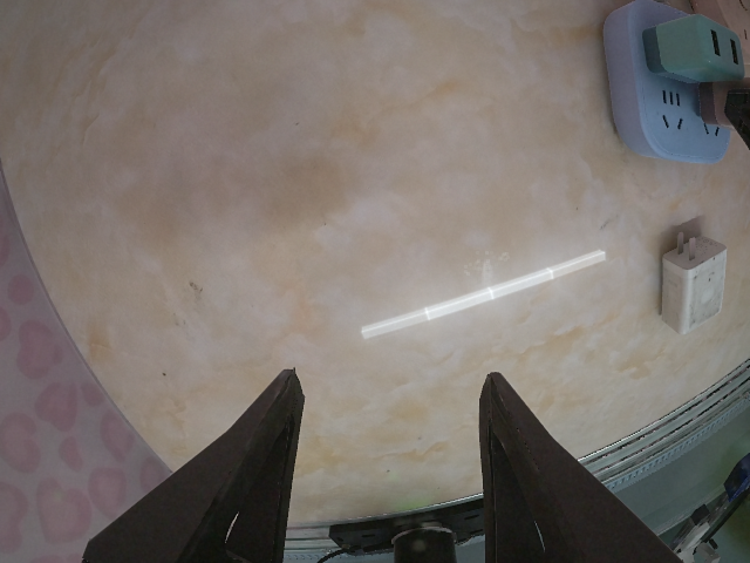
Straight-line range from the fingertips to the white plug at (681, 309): 224 mm.
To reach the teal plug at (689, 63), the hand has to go right.
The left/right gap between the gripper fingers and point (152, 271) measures 160 mm to the left.
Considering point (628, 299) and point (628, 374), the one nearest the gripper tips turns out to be point (628, 299).
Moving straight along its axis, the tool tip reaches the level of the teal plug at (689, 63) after 70 mm.
